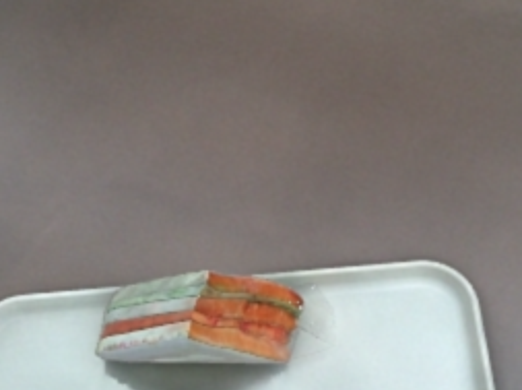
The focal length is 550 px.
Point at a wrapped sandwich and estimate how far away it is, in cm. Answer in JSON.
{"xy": [172, 306], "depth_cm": 31.6}
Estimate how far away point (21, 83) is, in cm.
59.0
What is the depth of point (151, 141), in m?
0.519
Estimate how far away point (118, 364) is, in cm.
39.8
